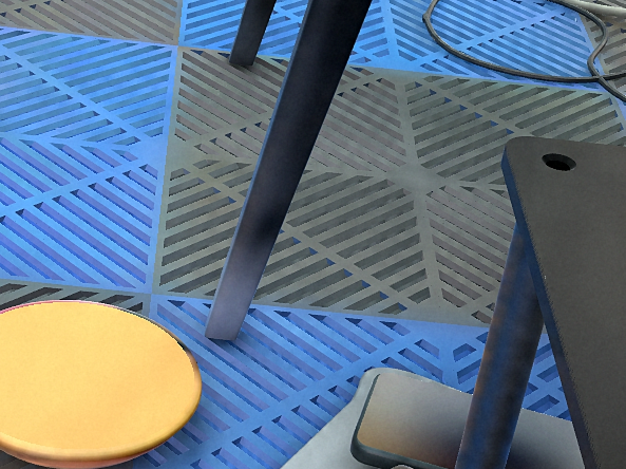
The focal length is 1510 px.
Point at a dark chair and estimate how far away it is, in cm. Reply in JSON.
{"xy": [298, 101], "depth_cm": 89.5}
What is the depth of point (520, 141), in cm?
56.6
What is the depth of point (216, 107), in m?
1.270
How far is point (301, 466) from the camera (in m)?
0.871
